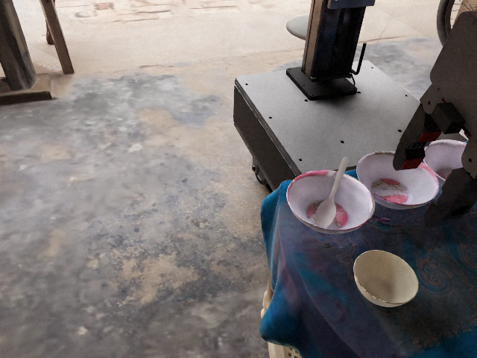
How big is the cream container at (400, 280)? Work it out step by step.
Actual size ≈ 9.8 cm
Opposite edges: (371, 250), (399, 305)
Size in pixels = √((399 - 371)² + (305 - 250)²) = 62 px
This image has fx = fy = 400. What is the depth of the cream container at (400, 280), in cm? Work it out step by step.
Distance from the camera = focal length · actual size / size in pixels = 400 · 9.8 / 62 = 63.2 cm
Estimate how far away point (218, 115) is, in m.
1.89
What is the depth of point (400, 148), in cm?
72.3
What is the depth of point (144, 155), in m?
1.64
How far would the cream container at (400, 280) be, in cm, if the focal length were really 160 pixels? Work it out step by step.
Distance from the camera = focal length · actual size / size in pixels = 160 · 9.8 / 62 = 25.3 cm
